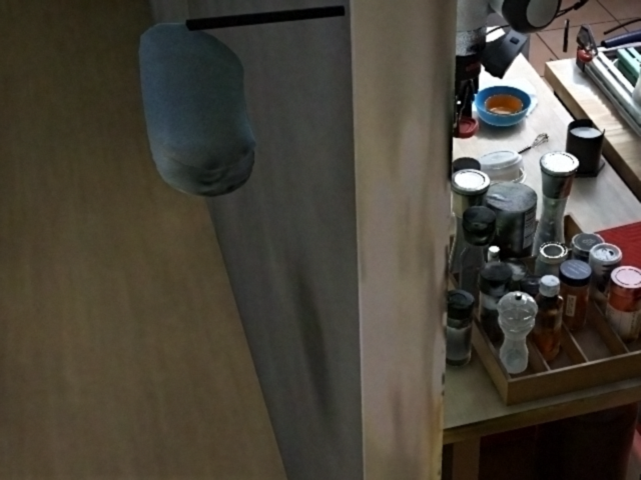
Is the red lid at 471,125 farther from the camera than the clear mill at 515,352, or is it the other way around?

The more distant is the red lid.

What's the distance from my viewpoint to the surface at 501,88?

The depth is 2.32 m.

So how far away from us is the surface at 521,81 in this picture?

I'd say 2.41 m.

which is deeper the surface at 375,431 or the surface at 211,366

The surface at 211,366 is farther.

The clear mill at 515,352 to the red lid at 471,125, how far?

That's roughly 0.63 m.

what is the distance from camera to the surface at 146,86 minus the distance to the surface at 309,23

That's about -0.27 m.

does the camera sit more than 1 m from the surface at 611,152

Yes.

